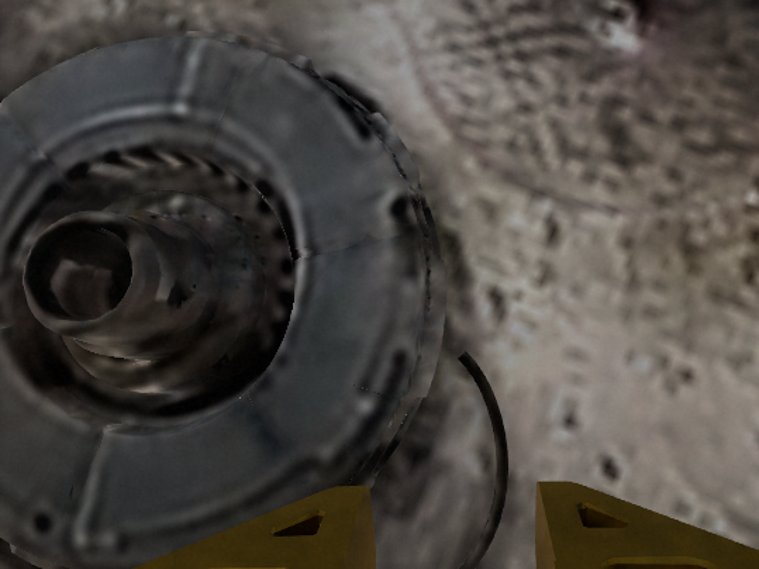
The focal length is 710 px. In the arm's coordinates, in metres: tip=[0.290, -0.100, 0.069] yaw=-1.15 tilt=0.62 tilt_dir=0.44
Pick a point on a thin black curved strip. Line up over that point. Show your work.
Thin black curved strip: at (499, 438)
Where the gripper would land: (462, 459)
Error right in the picture ≈ 0.007 m
Error up in the picture ≈ 0.004 m
Picture right, in the arm's axes = (cos(yaw), sin(yaw)) = (cos(-1.15), sin(-1.15)) = (0.408, -0.913)
Picture up, in the arm's axes = (-sin(yaw), cos(yaw)) = (0.913, 0.408)
Move = error right × picture right + error up × picture up = 0.007 × (0.408, -0.913) + 0.004 × (0.913, 0.408) = (0.007, -0.005) m
New position = tip + move = (0.290, -0.100) + (0.007, -0.005) = (0.297, -0.105) m
Distance to move = √(0.007² + (-0.005)²) = 0.009 m
Lined up before moving (within 0.02 m)? 0.009 < 0.02, so yes
